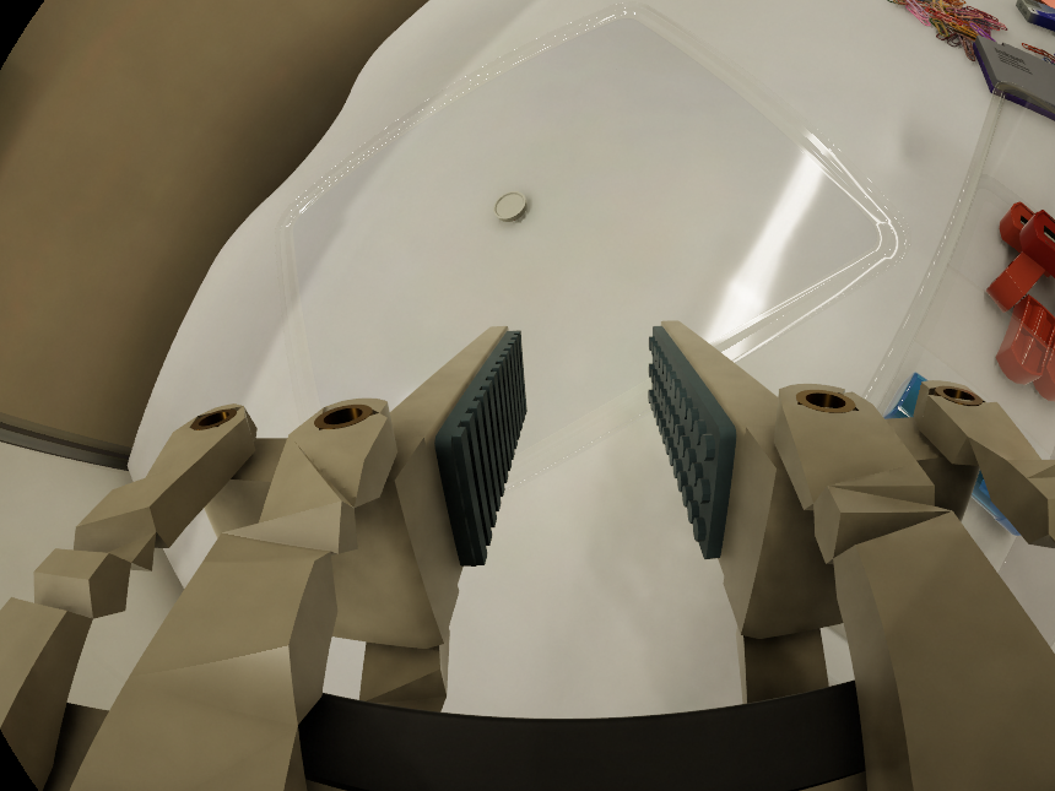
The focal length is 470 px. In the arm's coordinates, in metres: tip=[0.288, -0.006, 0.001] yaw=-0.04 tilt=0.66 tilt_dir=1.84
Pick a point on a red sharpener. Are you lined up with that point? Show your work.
Red sharpener: at (1049, 253)
Where the gripper would land if lowered straight down: (638, 434)
Gap right in the picture ≈ 0.187 m
Gap up in the picture ≈ 0.051 m
Picture right, in the arm's axes = (cos(yaw), sin(yaw)) = (cos(-0.04), sin(-0.04)) = (0.999, -0.040)
Picture up, in the arm's axes = (-sin(yaw), cos(yaw)) = (0.040, 0.999)
Move = gap right × picture right + gap up × picture up = 0.187 × (0.999, -0.040) + 0.051 × (0.040, 0.999) = (0.189, 0.043) m
New position = tip + move = (0.288, -0.006) + (0.189, 0.043) = (0.477, 0.037) m
Length of the move = √(0.189² + 0.043²) = 0.194 m
Lined up (within 0.02 m)? 0.194 ≥ 0.02, so no
